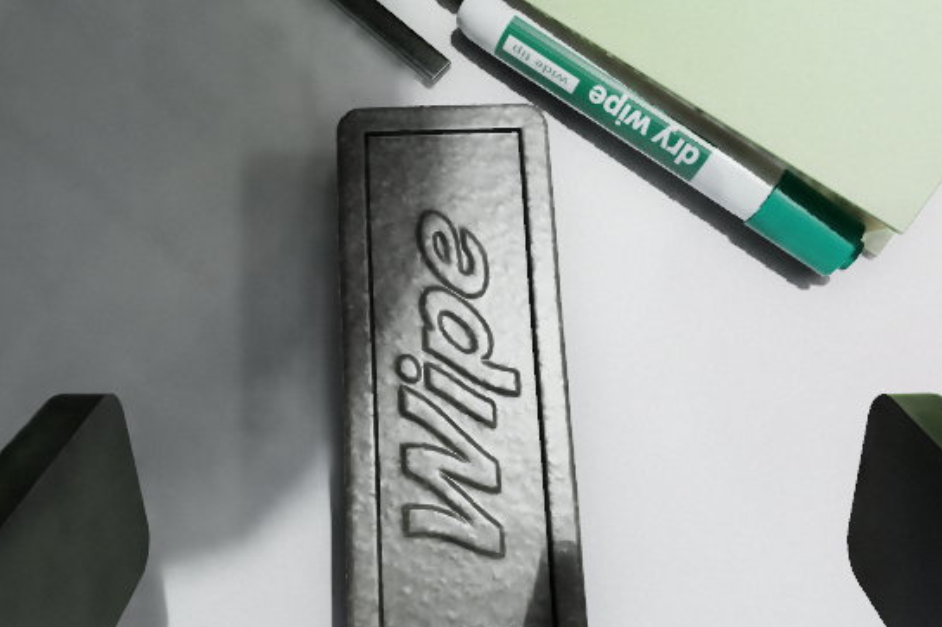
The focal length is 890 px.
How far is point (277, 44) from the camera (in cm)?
24.1
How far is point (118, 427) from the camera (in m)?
0.092
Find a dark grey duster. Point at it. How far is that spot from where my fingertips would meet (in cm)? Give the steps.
Where the fingertips would meet: pixel (493, 421), depth ≈ 10.5 cm
Dark grey duster: pixel (443, 323), depth ≈ 19.8 cm
Forward = object depth - fingertip depth = 19.8 - 10.5 = 9.3 cm
Right of the fingertips ≈ -0.9 cm
Down from the fingertips ≈ -0.8 cm
Straight-line distance = √(forward² + right² + down²) = √(9.3² + (-0.9)² + (-0.8)²) = 9.4 cm
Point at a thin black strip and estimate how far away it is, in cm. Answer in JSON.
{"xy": [396, 40], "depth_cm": 23.8}
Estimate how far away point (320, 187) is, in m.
0.232
